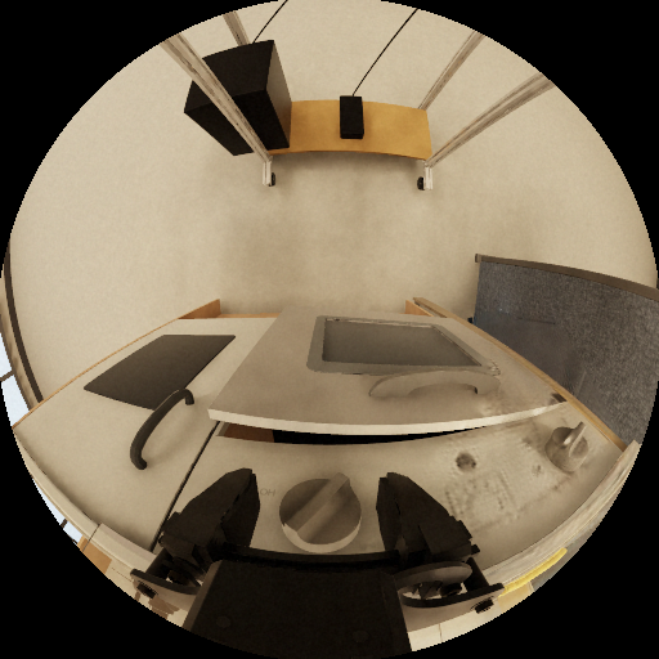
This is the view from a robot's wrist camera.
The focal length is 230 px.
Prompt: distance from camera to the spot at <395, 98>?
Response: 45.7 centimeters

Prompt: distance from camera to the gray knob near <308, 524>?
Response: 7.2 centimeters

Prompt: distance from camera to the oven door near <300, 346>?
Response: 24.6 centimeters

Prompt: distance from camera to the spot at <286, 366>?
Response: 20.2 centimeters

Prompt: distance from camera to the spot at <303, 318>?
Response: 35.0 centimeters

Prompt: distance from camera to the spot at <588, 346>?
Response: 21.9 centimeters

